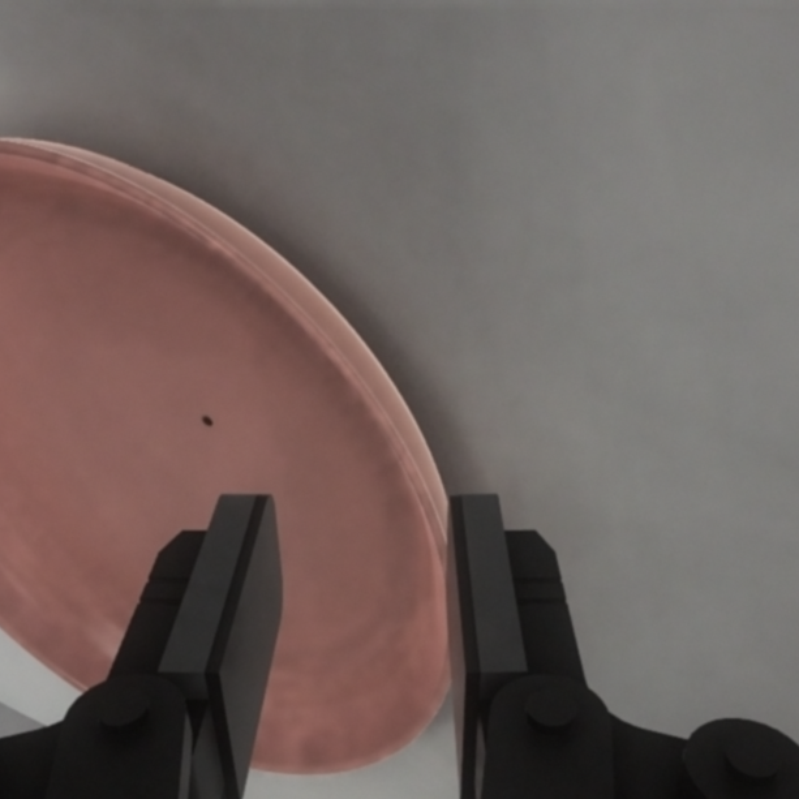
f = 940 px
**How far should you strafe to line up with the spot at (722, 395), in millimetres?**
right 69 millimetres

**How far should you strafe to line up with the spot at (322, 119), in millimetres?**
left 11 millimetres

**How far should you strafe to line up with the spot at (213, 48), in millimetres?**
left 33 millimetres

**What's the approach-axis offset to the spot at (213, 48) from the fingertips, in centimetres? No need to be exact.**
11 centimetres

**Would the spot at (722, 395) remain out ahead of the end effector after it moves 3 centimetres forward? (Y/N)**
Y

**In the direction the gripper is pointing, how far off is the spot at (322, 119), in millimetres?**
98 millimetres

